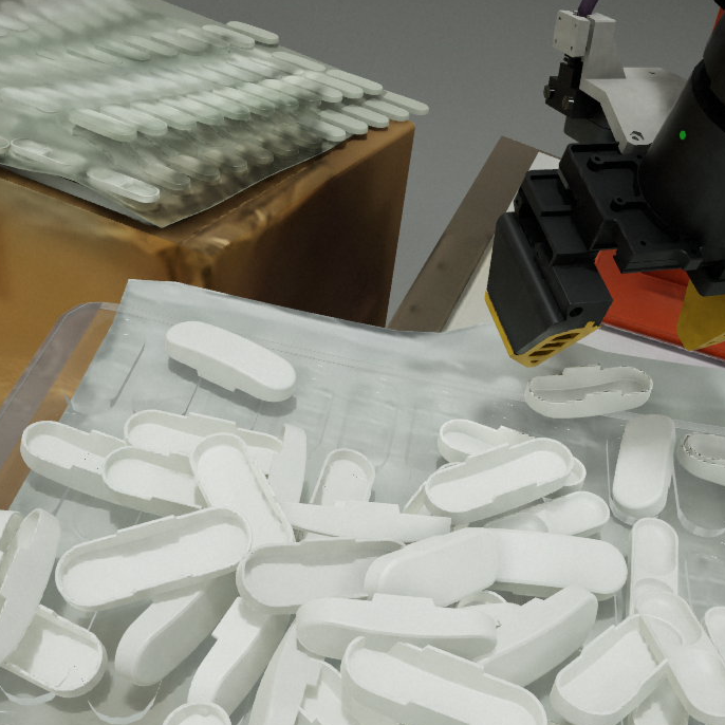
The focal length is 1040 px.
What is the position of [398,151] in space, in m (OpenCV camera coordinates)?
(0.036, -0.202, 1.041)

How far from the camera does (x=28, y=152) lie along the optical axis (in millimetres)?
844

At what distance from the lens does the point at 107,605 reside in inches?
13.84

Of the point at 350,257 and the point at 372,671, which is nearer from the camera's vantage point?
the point at 372,671

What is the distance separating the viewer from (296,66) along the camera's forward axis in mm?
1102

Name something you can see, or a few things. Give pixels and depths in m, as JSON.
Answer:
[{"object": "white shell", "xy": [626, 385], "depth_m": 0.532}]

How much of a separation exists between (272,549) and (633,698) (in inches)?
5.19

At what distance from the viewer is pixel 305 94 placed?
0.994 m

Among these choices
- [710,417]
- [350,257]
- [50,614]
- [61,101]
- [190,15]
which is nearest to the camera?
[50,614]

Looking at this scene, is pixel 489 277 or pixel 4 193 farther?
pixel 4 193

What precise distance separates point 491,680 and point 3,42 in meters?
0.909

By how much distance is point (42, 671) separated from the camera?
1.170ft

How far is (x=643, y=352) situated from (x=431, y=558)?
1.211ft

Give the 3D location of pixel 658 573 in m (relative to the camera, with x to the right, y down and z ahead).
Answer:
(0.121, 0.086, 0.417)

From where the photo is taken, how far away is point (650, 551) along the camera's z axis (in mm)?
429

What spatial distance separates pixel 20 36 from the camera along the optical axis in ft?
3.519

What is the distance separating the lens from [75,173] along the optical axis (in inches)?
32.59

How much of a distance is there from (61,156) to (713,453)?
57.3cm
